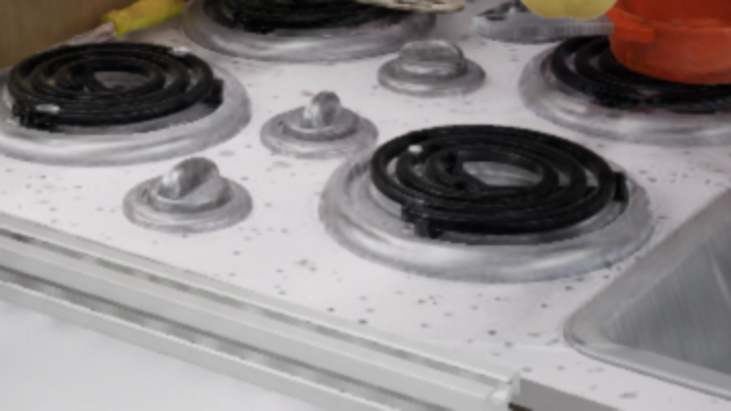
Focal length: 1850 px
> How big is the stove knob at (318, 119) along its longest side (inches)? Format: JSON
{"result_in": 1.3}
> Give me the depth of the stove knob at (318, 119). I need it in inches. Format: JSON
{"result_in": 32.3}
